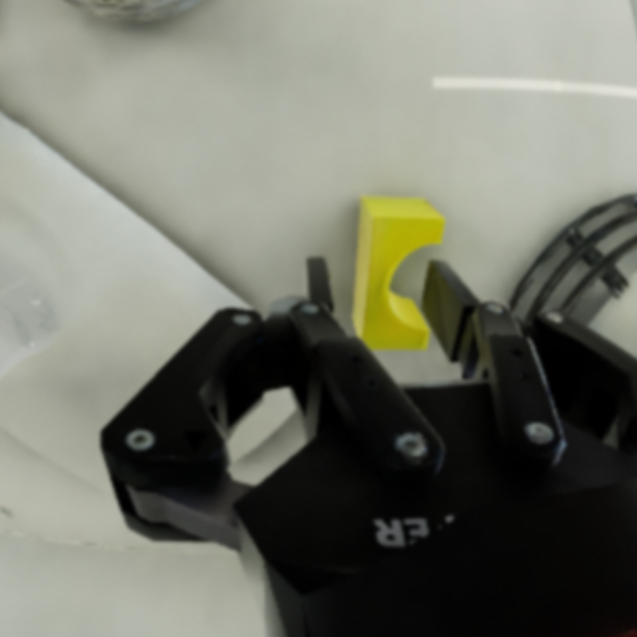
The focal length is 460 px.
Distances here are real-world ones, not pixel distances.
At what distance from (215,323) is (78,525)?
0.31m

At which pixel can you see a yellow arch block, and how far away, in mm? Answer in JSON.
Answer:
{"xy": [381, 252], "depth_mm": 181}

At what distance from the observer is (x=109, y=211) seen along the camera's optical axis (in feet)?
0.60

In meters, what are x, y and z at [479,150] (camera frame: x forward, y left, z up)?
(0.193, -0.075, 0.075)

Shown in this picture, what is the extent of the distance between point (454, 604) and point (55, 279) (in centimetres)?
22.8

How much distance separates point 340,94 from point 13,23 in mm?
158

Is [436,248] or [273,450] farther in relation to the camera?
[273,450]

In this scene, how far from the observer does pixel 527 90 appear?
7.09 inches

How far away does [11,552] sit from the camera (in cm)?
31.2

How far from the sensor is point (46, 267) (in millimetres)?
204

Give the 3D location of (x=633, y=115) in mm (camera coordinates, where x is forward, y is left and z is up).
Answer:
(186, -168, 99)

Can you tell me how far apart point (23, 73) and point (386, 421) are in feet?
0.69

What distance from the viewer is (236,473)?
0.28 m

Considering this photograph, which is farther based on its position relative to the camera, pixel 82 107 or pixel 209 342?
pixel 82 107

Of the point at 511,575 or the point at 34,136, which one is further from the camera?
the point at 34,136

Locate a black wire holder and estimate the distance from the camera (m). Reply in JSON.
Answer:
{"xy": [598, 265], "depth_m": 0.187}

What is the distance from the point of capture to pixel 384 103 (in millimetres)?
181

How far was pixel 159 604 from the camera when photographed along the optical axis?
0.945 ft

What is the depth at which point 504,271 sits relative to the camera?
8.82 inches
